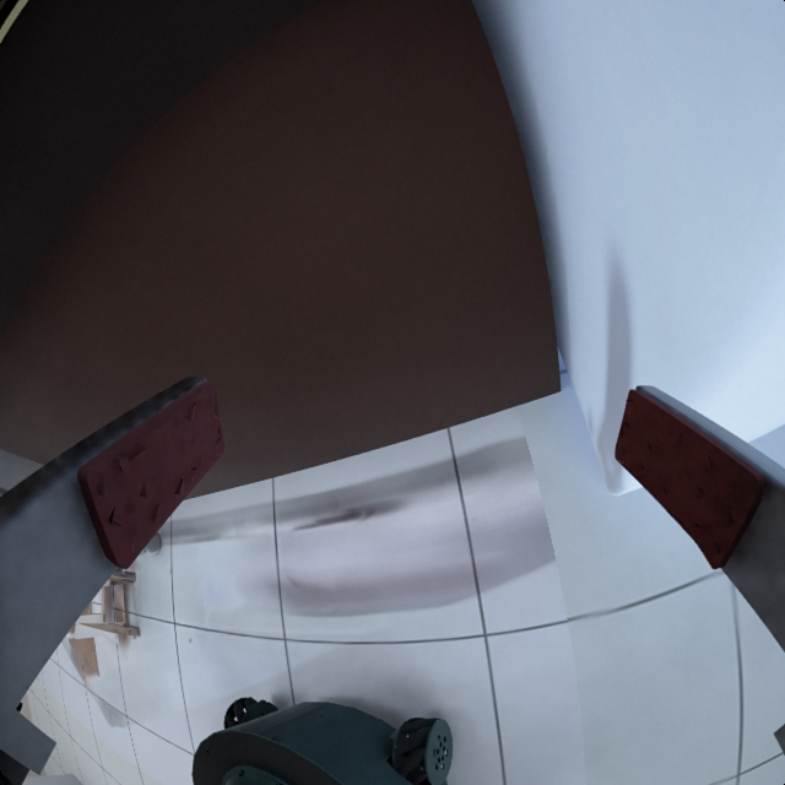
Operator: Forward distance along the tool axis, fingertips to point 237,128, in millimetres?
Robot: 186 millimetres
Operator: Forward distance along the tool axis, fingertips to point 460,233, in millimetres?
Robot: 298 millimetres
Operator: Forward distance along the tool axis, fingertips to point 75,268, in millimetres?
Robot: 217 millimetres
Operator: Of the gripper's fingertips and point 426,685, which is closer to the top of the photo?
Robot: the gripper's fingertips
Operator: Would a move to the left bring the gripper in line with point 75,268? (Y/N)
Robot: Y
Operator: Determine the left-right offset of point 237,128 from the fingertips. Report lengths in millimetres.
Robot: left: 123 millimetres
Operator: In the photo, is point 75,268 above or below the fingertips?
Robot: above
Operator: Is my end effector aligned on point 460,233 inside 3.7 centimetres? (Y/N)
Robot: N
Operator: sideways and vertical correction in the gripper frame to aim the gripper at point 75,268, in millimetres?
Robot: left: 327 millimetres, up: 59 millimetres
